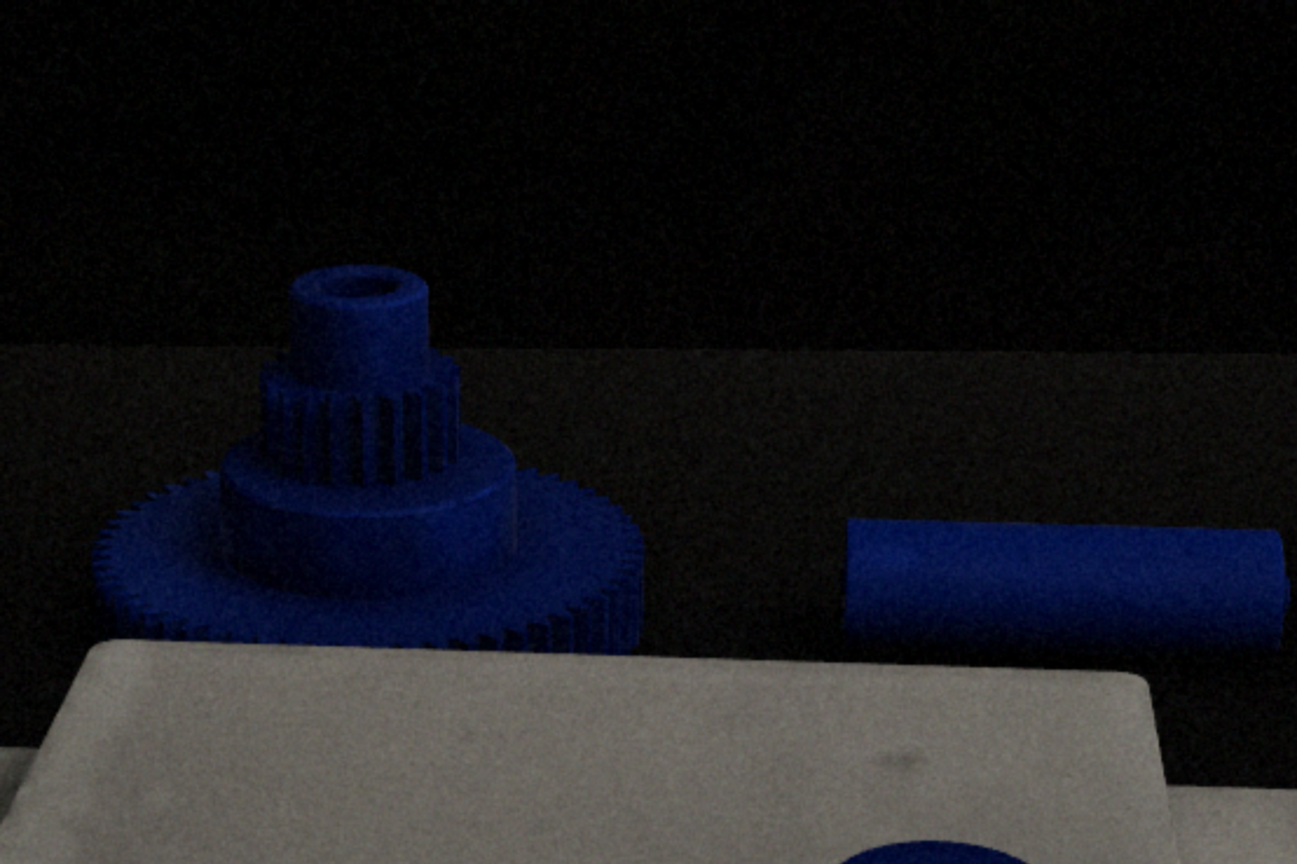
Question: Give the true size of the thin blue rod along its longest axis.
Answer: 50mm

Question: Grasp planning: width of the thin blue rod?
Answer: 15mm

Question: How far off is the thin blue rod from whoever took this picture?
Answer: 411mm

